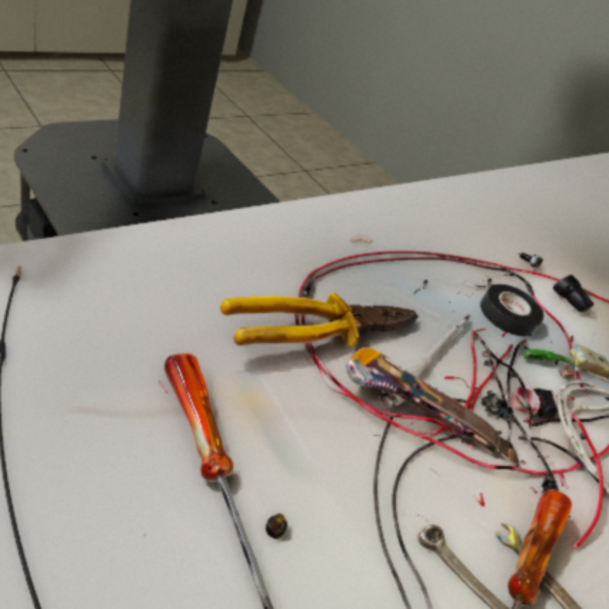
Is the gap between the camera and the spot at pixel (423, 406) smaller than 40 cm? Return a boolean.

False

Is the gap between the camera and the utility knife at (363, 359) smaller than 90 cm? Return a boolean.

True

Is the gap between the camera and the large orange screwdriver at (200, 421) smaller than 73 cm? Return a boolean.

True

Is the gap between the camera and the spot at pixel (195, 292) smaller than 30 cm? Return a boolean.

False

